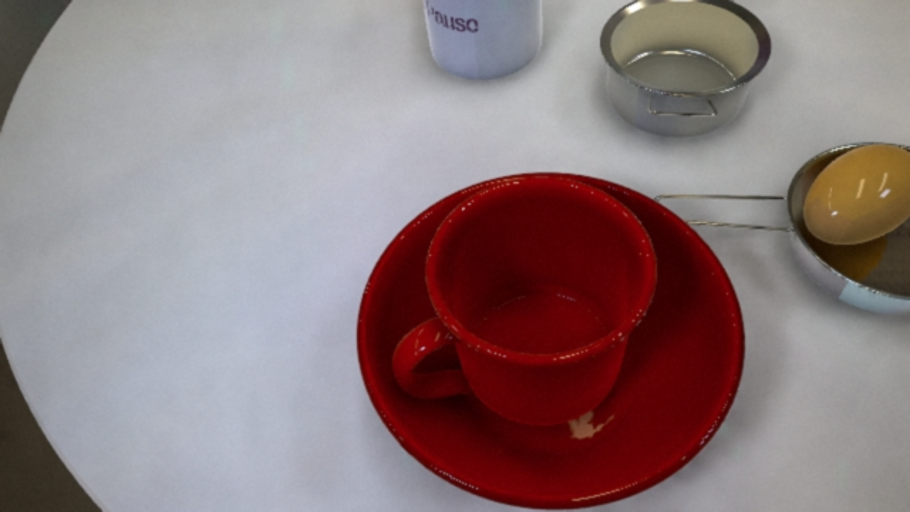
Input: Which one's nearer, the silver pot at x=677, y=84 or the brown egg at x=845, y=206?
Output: The brown egg.
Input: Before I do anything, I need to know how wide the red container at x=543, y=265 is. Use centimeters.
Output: 8.4cm.
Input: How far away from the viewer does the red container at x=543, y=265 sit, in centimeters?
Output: 34.3cm.
